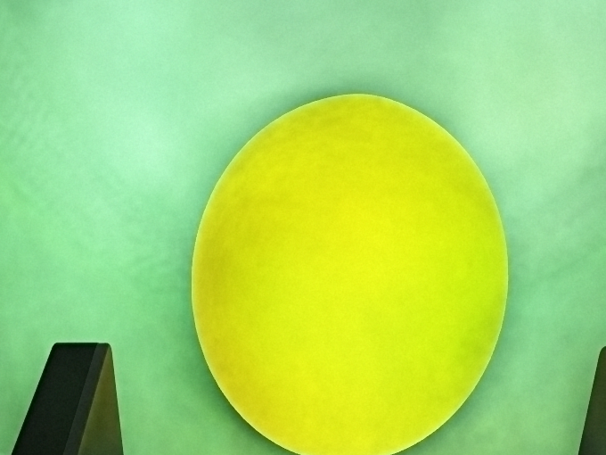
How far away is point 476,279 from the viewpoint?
0.400 feet

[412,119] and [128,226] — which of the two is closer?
[412,119]

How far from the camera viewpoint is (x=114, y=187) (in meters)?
0.160

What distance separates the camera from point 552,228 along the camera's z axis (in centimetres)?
16.8

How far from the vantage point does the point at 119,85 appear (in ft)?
0.482

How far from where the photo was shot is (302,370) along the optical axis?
0.120 m

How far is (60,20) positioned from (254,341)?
0.203 feet

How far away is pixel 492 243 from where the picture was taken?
126mm

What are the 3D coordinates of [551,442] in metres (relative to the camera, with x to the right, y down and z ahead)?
(0.042, 0.037, 0.148)

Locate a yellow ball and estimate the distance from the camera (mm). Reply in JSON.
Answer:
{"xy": [318, 225], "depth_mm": 116}

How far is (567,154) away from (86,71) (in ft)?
0.286

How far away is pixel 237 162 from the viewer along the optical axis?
0.130 m

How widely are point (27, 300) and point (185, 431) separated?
36mm

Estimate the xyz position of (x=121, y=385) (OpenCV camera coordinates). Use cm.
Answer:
(-3.2, 2.7, 14.8)

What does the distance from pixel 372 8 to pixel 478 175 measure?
0.109 feet

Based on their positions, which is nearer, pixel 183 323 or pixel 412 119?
pixel 412 119

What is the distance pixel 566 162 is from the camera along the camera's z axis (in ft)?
0.528
